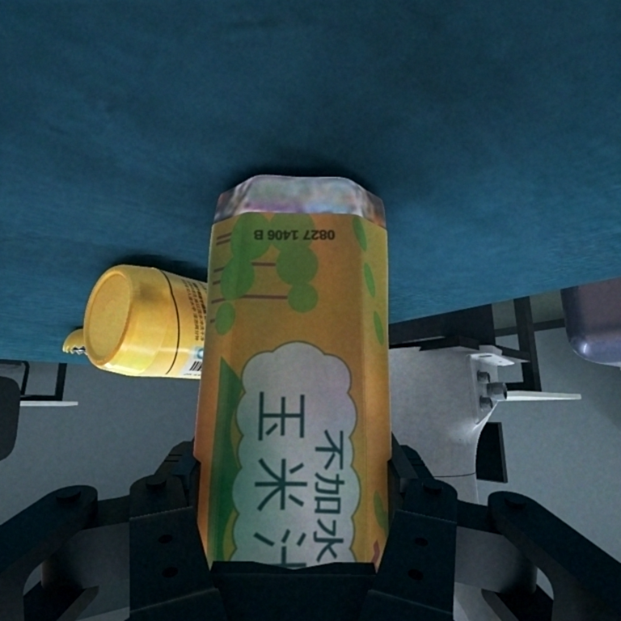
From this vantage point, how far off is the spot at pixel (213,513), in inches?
Somewhere near 4.4 inches.
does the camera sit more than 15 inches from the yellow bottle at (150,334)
Nope
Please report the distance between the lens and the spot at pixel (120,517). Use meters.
The depth is 0.099 meters.
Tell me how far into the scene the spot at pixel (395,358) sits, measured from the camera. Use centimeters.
Estimated at 48.7 centimeters.
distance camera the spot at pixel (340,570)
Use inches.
Its depth is about 3.1 inches.
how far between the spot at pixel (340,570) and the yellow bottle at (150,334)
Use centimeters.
Approximately 14.6 centimeters.
